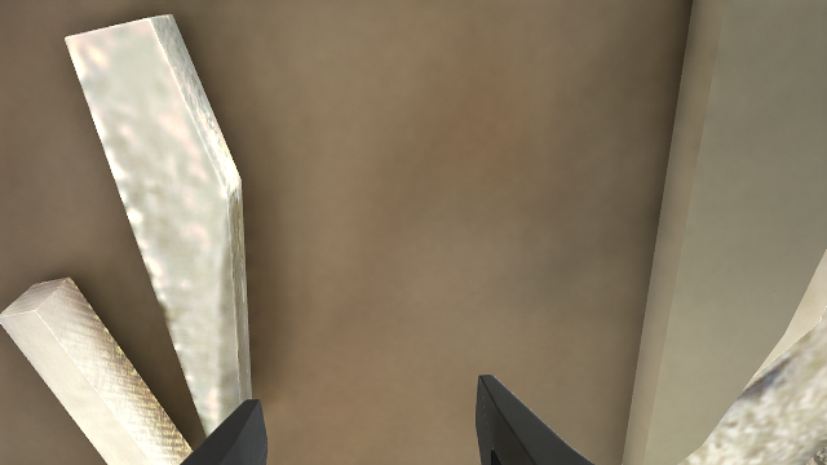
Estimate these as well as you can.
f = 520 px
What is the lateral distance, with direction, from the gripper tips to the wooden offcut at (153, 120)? left: 1.8 inches
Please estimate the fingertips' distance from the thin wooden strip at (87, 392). 3.5 inches
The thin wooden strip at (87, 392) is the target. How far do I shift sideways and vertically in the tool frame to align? left: 3.1 inches and down: 0.8 inches
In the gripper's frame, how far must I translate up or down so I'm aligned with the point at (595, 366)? down: 1.3 inches
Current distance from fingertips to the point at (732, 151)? 4.1 inches
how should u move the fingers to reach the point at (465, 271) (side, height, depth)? right: 1.1 inches, up: 0.2 inches and forward: 1.8 inches
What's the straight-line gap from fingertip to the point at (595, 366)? 3.6 inches
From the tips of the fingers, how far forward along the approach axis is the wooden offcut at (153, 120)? 1.4 inches
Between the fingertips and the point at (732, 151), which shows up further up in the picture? the point at (732, 151)
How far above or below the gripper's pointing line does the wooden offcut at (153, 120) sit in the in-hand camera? up: 2.1 inches
